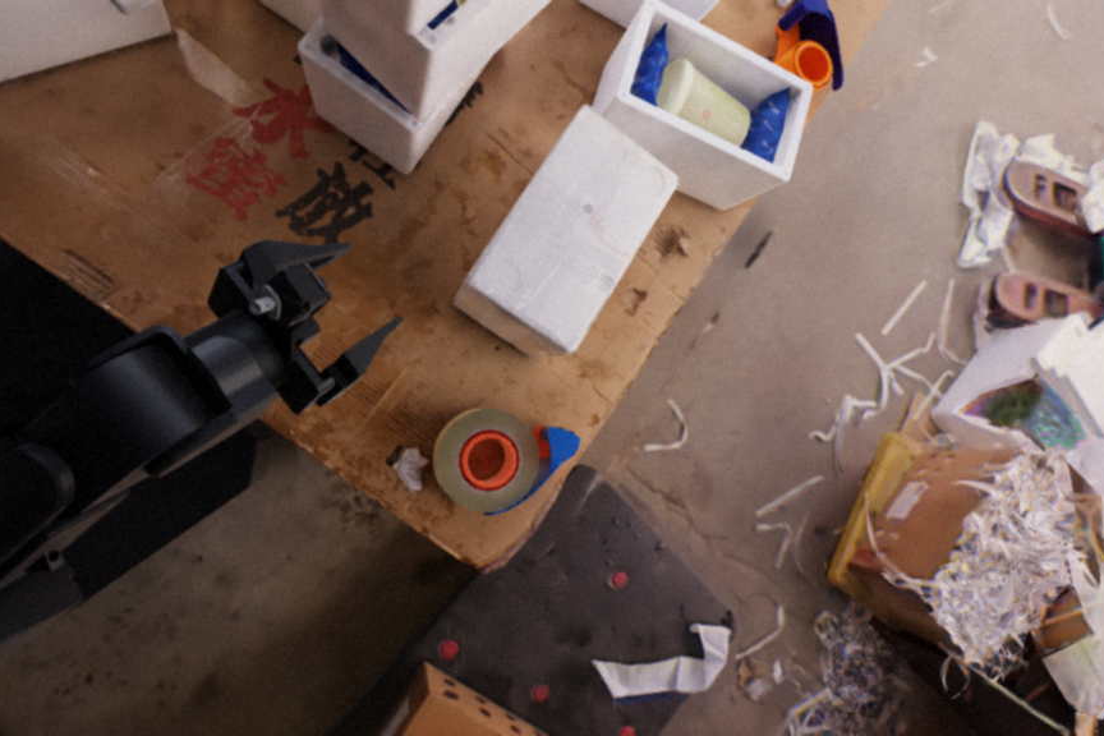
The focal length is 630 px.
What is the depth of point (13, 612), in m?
0.433
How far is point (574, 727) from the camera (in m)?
1.407
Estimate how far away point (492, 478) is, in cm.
83.2
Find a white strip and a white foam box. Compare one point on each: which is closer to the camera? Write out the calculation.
White strip: pixel (713, 644), depth ≈ 149.3 cm
White foam box: pixel (534, 277), depth ≈ 69.4 cm
Depths: 69.4 < 149.3
Answer: white foam box
